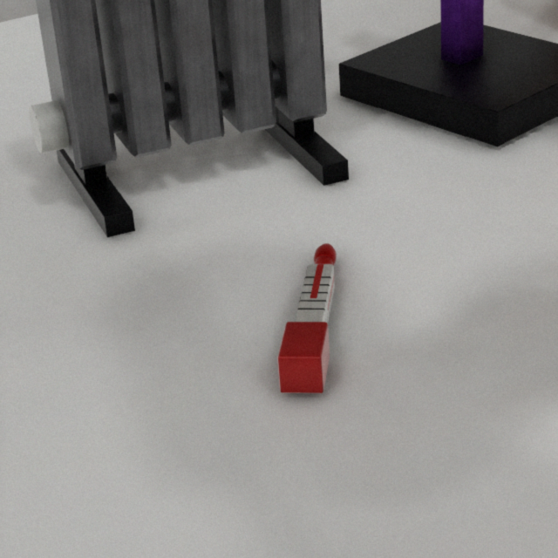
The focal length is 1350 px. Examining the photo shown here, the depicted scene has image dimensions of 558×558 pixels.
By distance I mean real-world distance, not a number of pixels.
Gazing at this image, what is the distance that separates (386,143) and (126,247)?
0.116m

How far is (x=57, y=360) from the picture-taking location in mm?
394

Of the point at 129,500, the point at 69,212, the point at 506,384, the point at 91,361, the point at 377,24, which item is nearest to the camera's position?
the point at 129,500

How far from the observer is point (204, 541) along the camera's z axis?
0.320 m

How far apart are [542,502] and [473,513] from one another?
0.017 metres

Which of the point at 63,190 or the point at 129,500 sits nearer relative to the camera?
the point at 129,500

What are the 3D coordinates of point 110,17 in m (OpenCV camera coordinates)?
(-0.056, -0.088, 0.452)

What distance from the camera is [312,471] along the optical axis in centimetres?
34.0

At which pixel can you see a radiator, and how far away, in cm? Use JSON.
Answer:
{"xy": [193, 50], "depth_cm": 46.3}

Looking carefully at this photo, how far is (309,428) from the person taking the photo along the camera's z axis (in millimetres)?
356

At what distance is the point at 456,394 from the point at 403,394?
0.047 feet

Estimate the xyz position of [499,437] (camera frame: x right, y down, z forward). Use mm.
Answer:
(56, 41, 347)

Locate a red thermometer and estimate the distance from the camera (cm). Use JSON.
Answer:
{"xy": [311, 356], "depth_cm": 36.2}

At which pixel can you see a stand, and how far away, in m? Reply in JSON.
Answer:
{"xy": [489, 104], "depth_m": 0.498}

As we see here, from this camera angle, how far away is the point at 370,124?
1.734ft

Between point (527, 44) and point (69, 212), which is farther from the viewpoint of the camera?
point (527, 44)

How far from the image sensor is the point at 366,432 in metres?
0.353

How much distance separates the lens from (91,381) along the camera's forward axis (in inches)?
15.08

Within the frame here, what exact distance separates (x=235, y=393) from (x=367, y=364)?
38 mm

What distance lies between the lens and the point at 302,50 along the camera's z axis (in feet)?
1.572
